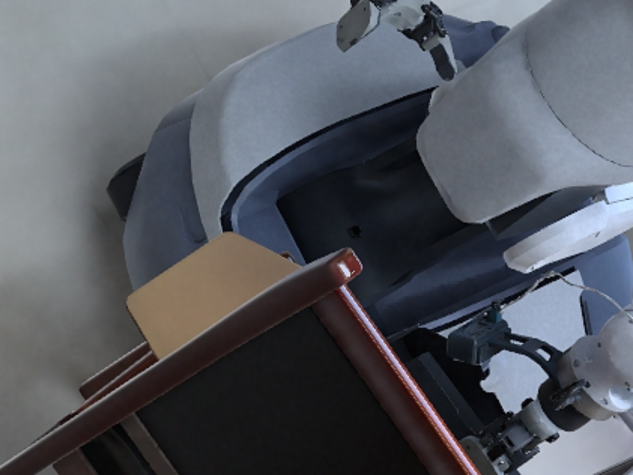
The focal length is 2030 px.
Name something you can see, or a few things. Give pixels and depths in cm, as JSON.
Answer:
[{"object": "wooden chair", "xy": [337, 409], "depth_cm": 184.9}]

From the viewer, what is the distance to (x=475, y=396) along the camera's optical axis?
7.175 ft

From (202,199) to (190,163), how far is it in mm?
74

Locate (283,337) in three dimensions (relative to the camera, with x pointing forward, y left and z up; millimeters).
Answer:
(1848, 30, -91)

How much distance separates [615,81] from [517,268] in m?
0.32

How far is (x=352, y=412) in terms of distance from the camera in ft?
6.03

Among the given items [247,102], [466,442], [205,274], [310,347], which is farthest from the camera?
[247,102]

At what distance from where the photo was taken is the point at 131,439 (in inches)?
83.03

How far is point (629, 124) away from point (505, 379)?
518 mm

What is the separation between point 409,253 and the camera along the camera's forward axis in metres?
2.76

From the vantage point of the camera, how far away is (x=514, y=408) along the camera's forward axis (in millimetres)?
2686

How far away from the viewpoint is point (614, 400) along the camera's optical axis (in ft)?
6.29

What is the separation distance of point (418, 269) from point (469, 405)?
23.38 inches

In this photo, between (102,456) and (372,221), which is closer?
(102,456)

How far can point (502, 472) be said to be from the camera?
2.00 meters

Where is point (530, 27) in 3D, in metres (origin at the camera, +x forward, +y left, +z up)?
(2.332, -0.245, 0.241)

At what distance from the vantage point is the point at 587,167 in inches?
90.89

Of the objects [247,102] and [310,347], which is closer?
[310,347]
